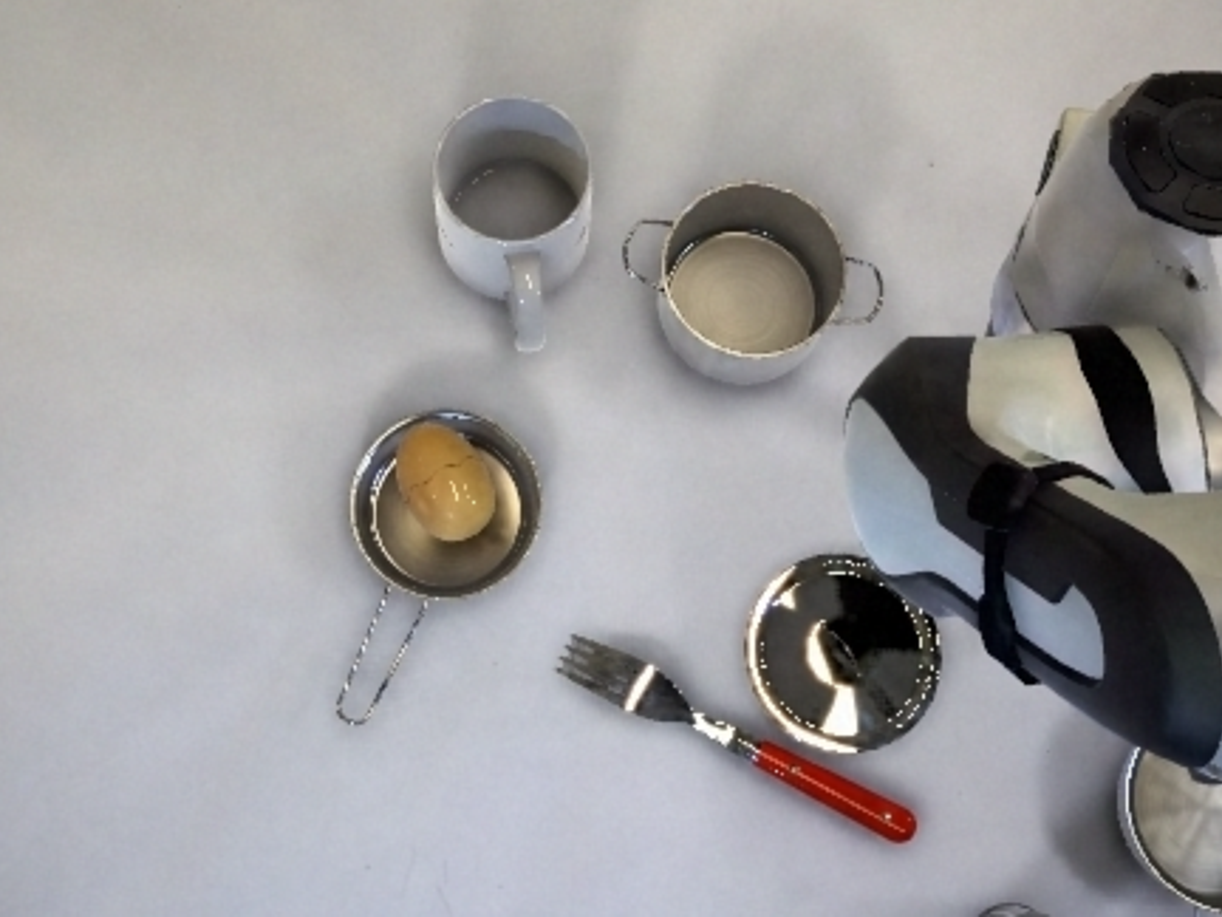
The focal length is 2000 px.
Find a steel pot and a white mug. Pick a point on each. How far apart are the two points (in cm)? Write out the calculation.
Steel pot: at (714, 309), depth ~ 108.0 cm
White mug: at (530, 230), depth ~ 108.9 cm
Gap across the image ~ 10.8 cm
Depth gap = 108.9 - 108.0 = 0.9 cm
Total distance = sqrt(gap across the image**2 + depth gap**2) = sqrt(10.8**2 + 0.9**2) = 10.8 cm
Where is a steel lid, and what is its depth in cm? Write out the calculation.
Position in the image: (883, 658)
Opposite edges: (763, 588), (913, 725)
Apparent span = sqrt((913 - 763)**2 + (725 - 588)**2) = 203 px
Real span ~ 10.0 cm
Distance from the camera = focal length * real span / apparent span = 2000 * 10.0 / 203 = 98.5 cm
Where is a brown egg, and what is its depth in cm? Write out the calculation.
Position in the image: (422, 459)
Opposite edges: (396, 471), (460, 435)
Apparent span = sqrt((460 - 396)**2 + (471 - 435)**2) = 73 px
Real span ~ 3.7 cm
Distance from the camera = focal length * real span / apparent span = 2000 * 3.7 / 73 = 101.4 cm
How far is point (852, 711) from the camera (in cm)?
101.2
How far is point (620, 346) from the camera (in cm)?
107.5
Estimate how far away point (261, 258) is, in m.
1.091
